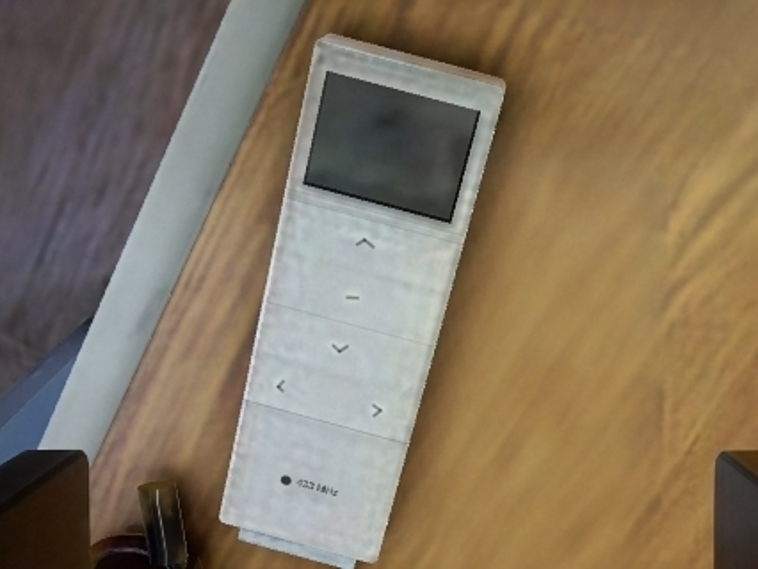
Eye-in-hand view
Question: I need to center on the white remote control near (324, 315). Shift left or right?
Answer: left

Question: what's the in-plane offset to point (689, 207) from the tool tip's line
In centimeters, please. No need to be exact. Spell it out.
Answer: seven centimetres to the right; four centimetres up

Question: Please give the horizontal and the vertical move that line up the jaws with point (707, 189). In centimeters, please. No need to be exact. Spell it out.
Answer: seven centimetres to the right; four centimetres up

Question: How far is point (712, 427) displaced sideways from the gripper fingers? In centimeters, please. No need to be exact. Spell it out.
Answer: eight centimetres to the right

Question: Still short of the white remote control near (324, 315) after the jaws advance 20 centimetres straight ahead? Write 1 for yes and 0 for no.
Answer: 0

